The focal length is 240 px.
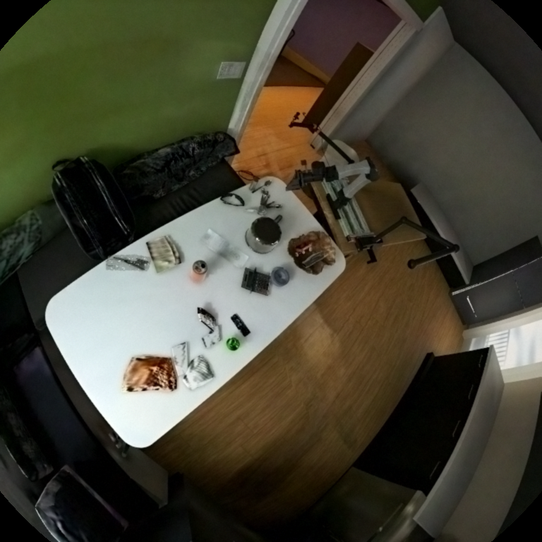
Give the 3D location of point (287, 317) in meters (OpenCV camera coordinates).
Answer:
(0.081, 0.229, 1.160)

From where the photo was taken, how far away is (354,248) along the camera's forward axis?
148.4 cm

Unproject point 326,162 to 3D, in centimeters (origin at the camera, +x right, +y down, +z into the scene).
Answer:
(53.2, -104.1, 211.3)

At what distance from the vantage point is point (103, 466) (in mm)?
714

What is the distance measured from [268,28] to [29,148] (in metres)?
1.372

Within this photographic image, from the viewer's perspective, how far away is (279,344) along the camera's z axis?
73.42 inches

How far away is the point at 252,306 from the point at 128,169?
1.043 meters

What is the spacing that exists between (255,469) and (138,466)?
2.934ft

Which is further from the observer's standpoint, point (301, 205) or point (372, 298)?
point (372, 298)

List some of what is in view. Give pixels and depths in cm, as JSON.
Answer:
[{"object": "patterned bolster cushion", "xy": [145, 170], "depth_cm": 117.8}, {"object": "snack bag", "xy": [155, 372], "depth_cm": 83.9}, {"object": "steel pot", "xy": [262, 243], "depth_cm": 113.6}, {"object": "flat striped rectangle", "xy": [161, 248], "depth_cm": 102.5}, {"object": "packet", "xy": [200, 369], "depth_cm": 91.9}, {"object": "white sachet", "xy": [183, 355], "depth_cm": 91.5}]

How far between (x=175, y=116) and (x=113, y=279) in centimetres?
99.9

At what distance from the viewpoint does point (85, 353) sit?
29.60 inches

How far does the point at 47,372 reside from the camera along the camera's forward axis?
77.8 cm

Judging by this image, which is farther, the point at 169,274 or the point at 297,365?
the point at 297,365

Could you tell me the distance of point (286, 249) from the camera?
1296 millimetres

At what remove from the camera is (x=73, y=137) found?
2.508 feet

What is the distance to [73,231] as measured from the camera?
0.862 m

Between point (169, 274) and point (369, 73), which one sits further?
point (369, 73)
